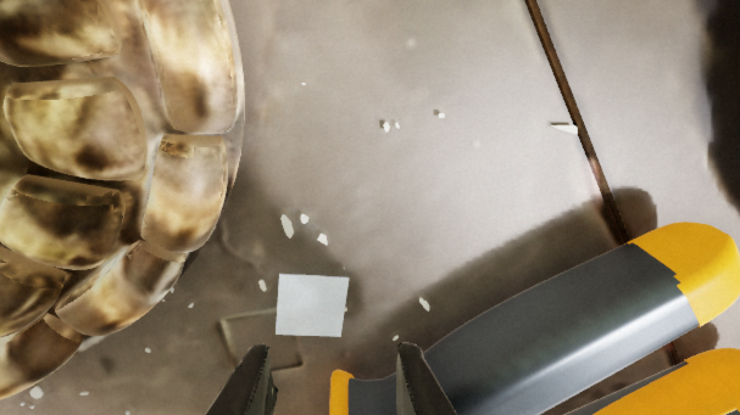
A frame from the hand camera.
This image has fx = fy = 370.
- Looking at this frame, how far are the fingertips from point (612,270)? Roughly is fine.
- It's 0.07 m.
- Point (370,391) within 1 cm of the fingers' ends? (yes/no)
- No.
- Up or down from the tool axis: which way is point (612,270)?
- Go up.
